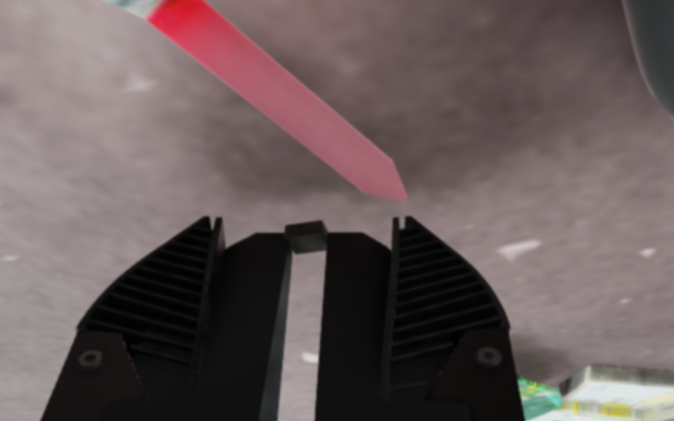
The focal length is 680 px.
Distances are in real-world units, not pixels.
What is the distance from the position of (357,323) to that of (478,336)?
25 mm

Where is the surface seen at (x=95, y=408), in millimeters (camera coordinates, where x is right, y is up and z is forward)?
(-42, -34, 119)

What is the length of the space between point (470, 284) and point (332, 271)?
1.28 inches

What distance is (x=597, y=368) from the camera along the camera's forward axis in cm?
27.5

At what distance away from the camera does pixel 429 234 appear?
159mm

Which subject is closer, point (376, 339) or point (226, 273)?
point (376, 339)

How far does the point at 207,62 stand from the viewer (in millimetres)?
119

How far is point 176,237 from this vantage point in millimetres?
159

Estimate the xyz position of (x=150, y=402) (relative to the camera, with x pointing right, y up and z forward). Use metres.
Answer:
(-0.033, -0.034, 0.120)

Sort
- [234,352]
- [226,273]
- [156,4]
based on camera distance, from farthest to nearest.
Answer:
1. [226,273]
2. [234,352]
3. [156,4]

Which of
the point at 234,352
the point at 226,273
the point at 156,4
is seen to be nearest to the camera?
the point at 156,4

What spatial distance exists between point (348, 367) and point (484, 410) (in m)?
0.026

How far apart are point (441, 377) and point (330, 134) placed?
1.96 inches

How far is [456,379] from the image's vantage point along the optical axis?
0.403ft

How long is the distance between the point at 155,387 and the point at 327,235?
6.3 centimetres

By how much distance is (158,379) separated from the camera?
0.125 metres

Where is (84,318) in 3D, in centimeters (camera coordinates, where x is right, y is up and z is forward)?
(-5.1, -2.2, 13.8)

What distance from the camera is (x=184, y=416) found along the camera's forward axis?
0.117m

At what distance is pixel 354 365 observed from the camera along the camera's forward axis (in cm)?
12.8

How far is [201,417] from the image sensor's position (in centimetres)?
11.6

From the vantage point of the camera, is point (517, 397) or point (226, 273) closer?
point (517, 397)

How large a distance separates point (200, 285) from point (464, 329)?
57mm
